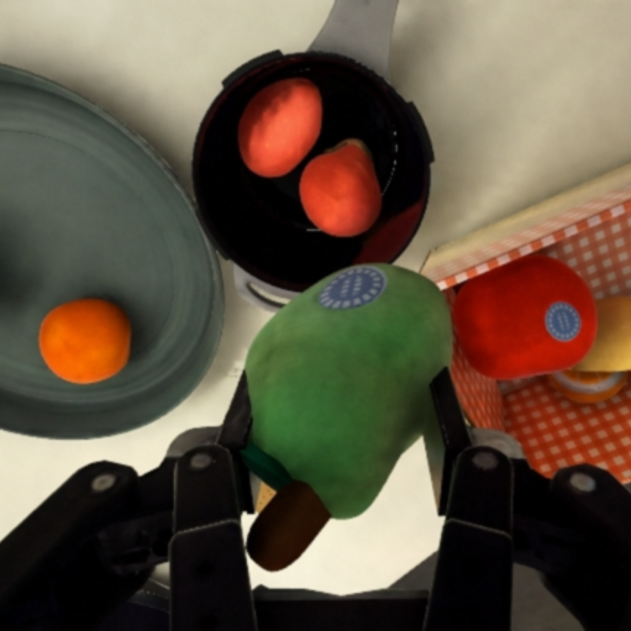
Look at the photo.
shift to point the jaws at the pink red plush toy at 289,136	Left: 1.2 inches, up: 2.1 inches
the red plush toy at 529,327 left-right offset from the jaws	Right: 3.9 inches
the orange plush toy at 83,351 lateral position vs fingertips	Left: 6.5 inches
the pink red plush toy at 289,136 camera depth	10.2 inches
